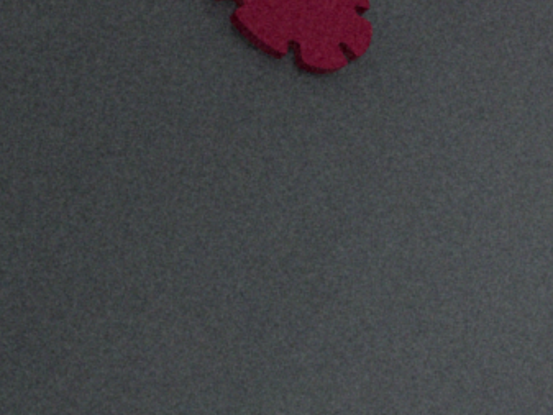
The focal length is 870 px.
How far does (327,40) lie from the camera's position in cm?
13.9

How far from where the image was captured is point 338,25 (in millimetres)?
142

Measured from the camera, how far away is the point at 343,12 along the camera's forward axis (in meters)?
0.14

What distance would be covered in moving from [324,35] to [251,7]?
1.3 cm

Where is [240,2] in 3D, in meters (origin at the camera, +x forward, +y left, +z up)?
(0.132, 0.005, 0.031)

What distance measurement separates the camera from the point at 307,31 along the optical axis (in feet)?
0.45

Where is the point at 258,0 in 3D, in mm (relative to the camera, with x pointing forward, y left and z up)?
(133, 3, 31)

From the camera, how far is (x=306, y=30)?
13.7cm

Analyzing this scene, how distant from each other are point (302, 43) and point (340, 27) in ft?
0.04

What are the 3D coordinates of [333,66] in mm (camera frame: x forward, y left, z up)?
(137, -9, 22)

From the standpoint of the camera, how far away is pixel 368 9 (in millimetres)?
149

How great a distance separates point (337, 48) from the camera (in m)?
0.14

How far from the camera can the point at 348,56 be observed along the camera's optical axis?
0.467ft

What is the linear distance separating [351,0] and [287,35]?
0.02 m

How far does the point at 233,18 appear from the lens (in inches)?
5.10
